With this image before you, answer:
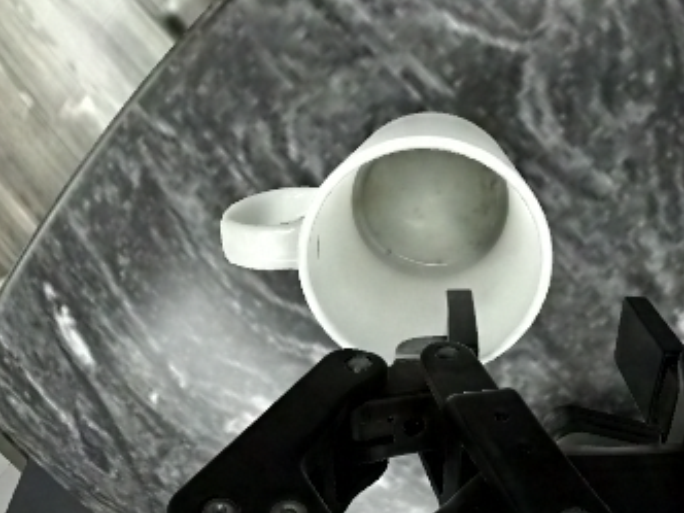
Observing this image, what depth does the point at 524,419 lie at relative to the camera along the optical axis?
0.086 metres

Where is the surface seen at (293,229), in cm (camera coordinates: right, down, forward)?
(-1.7, -0.9, 19.8)

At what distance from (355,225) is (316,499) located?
0.195 metres

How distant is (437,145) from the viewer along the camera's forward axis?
0.167 meters

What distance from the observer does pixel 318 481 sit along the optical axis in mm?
98

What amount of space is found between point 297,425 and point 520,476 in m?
0.038

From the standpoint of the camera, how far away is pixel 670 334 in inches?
4.96

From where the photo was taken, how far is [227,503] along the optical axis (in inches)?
2.98

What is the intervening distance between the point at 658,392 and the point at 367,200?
17.0 centimetres

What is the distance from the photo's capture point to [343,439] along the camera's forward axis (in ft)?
0.388

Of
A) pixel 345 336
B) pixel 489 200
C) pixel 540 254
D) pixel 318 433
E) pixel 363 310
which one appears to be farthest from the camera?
pixel 489 200

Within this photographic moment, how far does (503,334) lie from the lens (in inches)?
7.39

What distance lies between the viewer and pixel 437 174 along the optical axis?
0.258m

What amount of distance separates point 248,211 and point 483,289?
0.335 ft

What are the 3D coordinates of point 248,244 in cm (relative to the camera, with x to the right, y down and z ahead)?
(-3.3, -0.4, 20.1)

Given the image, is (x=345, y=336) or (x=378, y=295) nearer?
(x=345, y=336)

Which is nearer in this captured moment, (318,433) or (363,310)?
(318,433)

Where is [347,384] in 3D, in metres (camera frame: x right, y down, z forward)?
(0.001, 0.024, 0.107)

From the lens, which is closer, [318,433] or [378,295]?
[318,433]

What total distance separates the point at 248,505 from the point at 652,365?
0.101m

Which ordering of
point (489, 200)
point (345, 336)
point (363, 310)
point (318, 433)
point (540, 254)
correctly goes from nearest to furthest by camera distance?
point (318, 433), point (540, 254), point (345, 336), point (363, 310), point (489, 200)

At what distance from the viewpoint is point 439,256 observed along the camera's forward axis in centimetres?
27.1

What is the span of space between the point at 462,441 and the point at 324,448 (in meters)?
0.023
